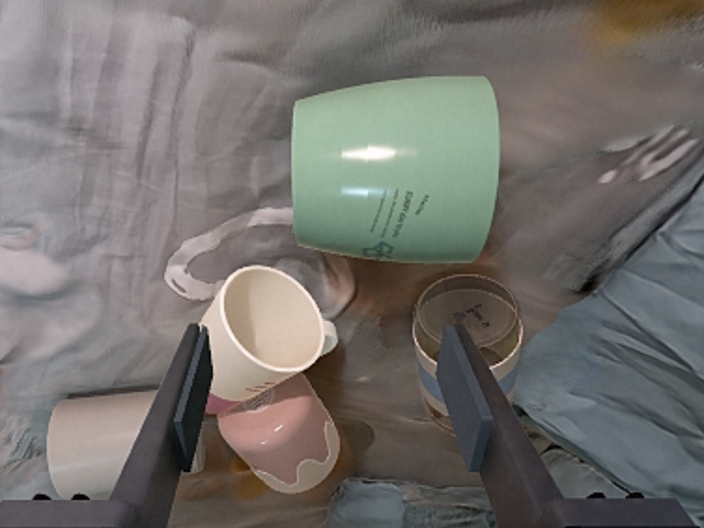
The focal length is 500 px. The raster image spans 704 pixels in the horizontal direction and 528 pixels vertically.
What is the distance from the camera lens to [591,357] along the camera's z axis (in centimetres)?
44.8

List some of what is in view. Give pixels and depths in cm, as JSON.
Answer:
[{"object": "green mug", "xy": [348, 198], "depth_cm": 22.6}]

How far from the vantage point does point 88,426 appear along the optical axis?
1.215ft

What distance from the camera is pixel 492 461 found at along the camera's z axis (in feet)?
0.436

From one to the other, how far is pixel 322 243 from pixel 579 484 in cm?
44.1

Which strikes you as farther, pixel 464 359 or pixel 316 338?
pixel 316 338

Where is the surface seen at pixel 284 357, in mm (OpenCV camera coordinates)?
(-55, 72, 371)

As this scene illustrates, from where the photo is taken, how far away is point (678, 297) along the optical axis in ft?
1.192

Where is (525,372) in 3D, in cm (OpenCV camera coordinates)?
(15.2, 10.1, 46.9)

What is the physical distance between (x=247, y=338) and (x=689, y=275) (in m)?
0.312

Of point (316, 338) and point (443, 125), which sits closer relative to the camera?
point (443, 125)

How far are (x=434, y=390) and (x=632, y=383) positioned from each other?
173mm

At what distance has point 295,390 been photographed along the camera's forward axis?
391 mm

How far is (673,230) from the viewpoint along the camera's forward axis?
0.348 meters

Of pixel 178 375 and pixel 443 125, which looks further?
pixel 443 125

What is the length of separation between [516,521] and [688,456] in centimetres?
41.1

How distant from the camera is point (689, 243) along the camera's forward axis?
0.342 metres

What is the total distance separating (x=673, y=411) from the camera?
0.423 m
